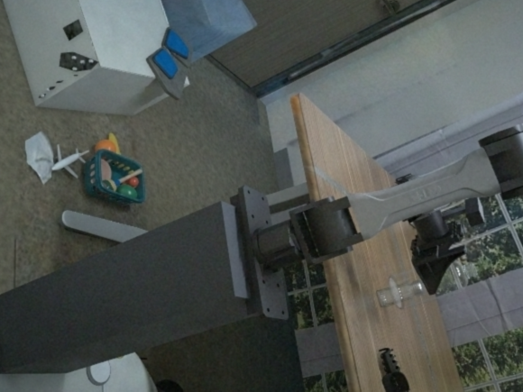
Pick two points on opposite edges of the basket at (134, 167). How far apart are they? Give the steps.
Physical span ≈ 21.3 cm
Edges: (84, 168), (144, 188)
Apparent span = √((144 − 84)² + (188 − 168)²) = 63 px
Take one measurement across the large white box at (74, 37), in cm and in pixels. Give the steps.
Physical span ≈ 48.0 cm
Edges: (14, 37), (162, 37)
Apparent span = 162 − 14 = 148 px
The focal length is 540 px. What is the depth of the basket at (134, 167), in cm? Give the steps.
Depth = focal length × physical span ÷ apparent span = 540 × 21.3 ÷ 63 = 182.6 cm
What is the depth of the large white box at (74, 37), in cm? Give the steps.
Depth = focal length × physical span ÷ apparent span = 540 × 48.0 ÷ 148 = 175.1 cm
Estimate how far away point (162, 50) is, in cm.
188.1
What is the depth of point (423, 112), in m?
2.754
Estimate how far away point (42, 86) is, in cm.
169.8
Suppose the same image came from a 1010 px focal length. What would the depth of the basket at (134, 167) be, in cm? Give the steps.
Depth = focal length × physical span ÷ apparent span = 1010 × 21.3 ÷ 63 = 341.5 cm
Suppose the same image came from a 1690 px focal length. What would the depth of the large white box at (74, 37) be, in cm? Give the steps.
Depth = focal length × physical span ÷ apparent span = 1690 × 48.0 ÷ 148 = 548.1 cm
